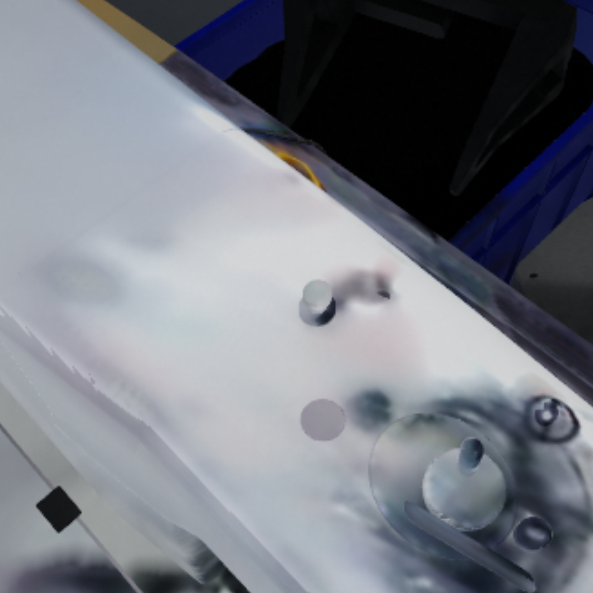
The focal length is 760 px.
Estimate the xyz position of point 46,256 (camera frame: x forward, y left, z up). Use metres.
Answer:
(0.252, 0.083, 0.013)

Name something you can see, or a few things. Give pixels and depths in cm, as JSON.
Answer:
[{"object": "white sewing machine", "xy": [233, 423], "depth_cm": 21.8}]

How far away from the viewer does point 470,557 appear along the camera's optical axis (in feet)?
0.618

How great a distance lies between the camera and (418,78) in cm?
121.4

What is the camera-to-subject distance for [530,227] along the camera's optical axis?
4.093 feet

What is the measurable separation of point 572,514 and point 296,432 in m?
0.077

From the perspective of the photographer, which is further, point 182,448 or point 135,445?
point 135,445

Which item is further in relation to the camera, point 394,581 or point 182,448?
point 182,448

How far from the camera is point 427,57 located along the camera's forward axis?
1237 millimetres

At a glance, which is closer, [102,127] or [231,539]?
[231,539]

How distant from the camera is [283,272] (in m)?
0.246

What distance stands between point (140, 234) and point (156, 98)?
65 millimetres

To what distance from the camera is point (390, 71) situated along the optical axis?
122.3cm

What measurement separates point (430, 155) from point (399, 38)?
0.260 m

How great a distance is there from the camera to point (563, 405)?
0.219 meters

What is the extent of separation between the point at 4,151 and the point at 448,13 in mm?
226

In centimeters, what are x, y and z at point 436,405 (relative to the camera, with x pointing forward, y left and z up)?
(22.0, -4.0, -3.1)

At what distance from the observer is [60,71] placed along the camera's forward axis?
30.0cm
